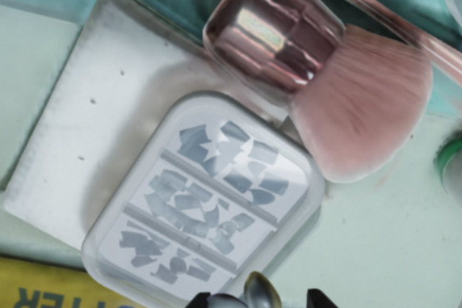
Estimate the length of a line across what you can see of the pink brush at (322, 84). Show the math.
Real size ≈ 7.5 cm
Edge pixels: (210, 16), (410, 137)
Apparent size = sqrt((410 - 210)^2 + (137 - 16)^2) = 234 px
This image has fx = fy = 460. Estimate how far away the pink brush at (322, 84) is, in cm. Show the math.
Depth = focal length * real size / apparent size = 460 * 7.5 / 234 = 14.7 cm
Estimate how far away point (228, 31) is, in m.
0.148
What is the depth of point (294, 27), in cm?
14.5
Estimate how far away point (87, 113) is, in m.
0.184
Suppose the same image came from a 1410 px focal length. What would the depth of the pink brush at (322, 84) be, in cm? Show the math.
Depth = focal length * real size / apparent size = 1410 * 7.5 / 234 = 45.2 cm
